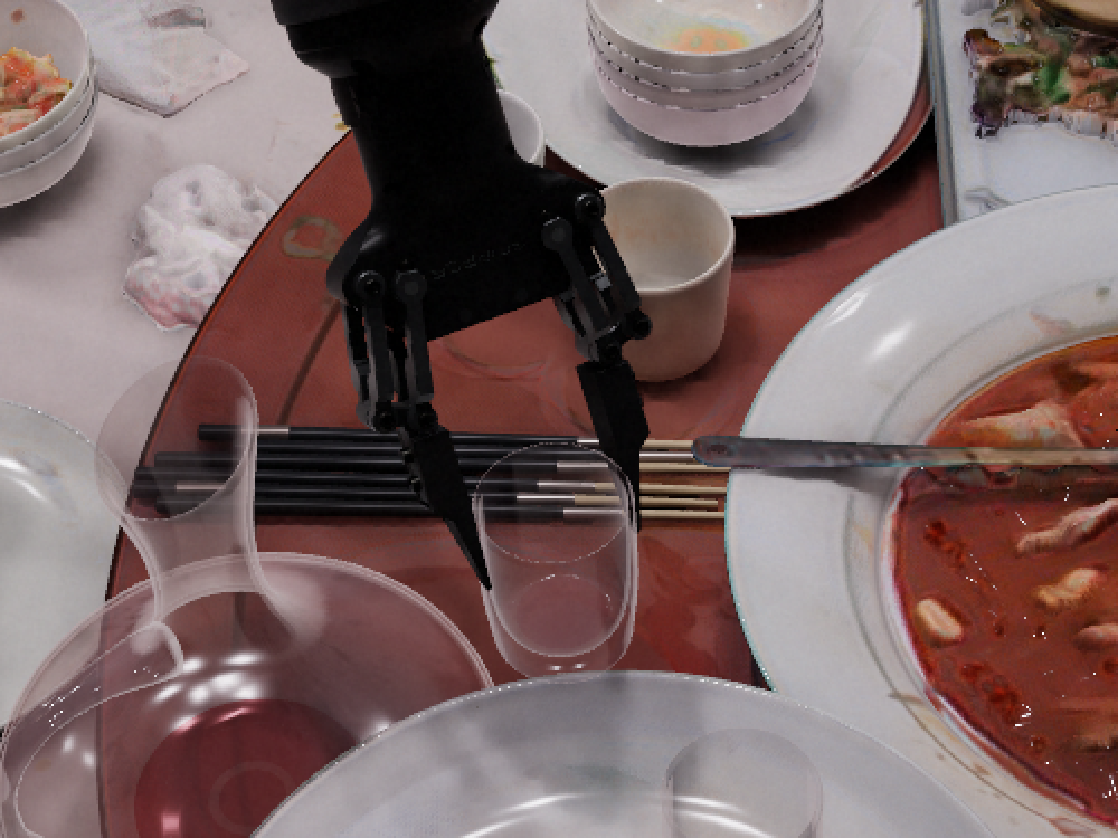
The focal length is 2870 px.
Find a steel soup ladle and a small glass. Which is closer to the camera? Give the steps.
Steel soup ladle: at (716, 450), depth ~ 115.3 cm
Small glass: at (528, 544), depth ~ 100.7 cm
Compare the depths: 100.7 < 115.3
Closer: small glass
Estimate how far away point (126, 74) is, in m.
1.546
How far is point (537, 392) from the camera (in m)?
1.304
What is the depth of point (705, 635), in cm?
120.2
